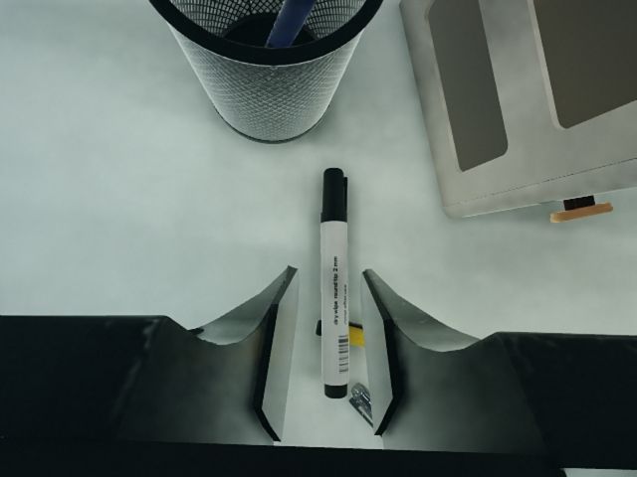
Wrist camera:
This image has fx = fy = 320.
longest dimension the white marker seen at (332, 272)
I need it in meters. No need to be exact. It measures roughly 0.10 m.
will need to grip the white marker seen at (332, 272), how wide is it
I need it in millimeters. Around 15 mm, I'd say.
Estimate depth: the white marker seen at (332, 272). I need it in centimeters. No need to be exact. Roughly 18 cm from the viewpoint.
